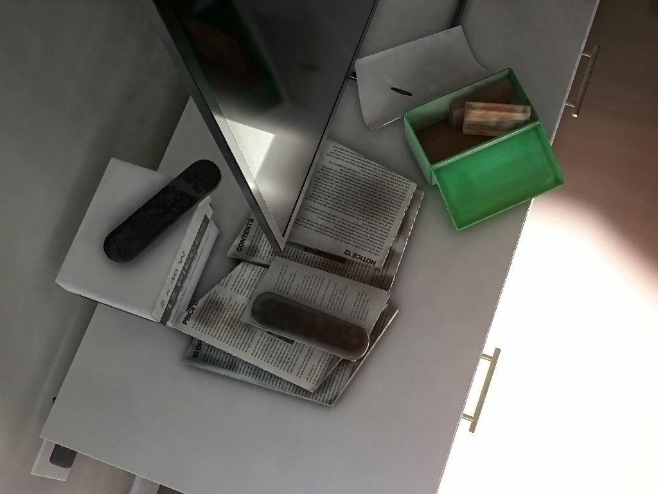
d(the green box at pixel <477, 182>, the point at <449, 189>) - 34 mm
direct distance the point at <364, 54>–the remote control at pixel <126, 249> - 422 mm
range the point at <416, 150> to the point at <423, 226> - 92 mm
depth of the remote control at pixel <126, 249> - 1001 mm
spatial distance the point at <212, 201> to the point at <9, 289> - 285 mm
